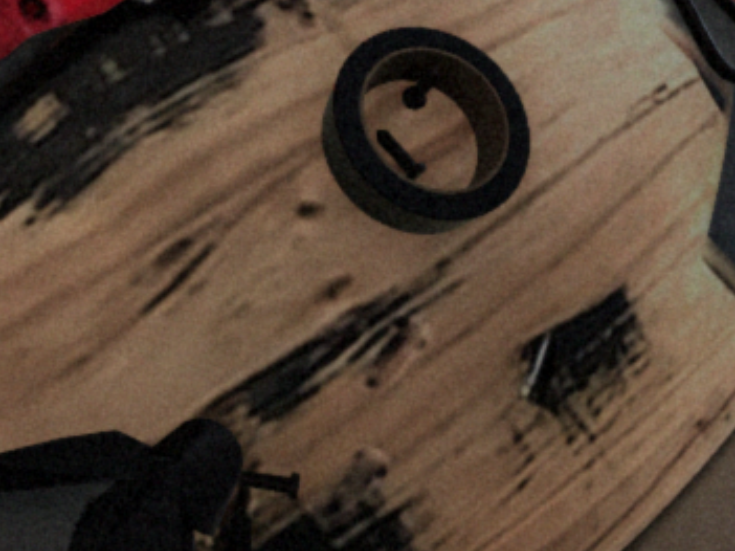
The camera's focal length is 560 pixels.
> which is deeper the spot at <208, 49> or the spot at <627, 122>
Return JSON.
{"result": "spot at <627, 122>"}
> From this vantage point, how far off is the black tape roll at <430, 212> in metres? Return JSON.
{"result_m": 0.120}
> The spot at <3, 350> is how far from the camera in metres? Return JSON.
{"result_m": 0.109}
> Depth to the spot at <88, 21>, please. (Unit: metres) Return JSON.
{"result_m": 0.124}
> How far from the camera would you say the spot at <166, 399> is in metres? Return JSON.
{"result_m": 0.117}
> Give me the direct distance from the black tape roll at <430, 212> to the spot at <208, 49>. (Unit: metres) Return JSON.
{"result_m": 0.069}
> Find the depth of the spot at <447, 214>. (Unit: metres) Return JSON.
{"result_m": 0.121}
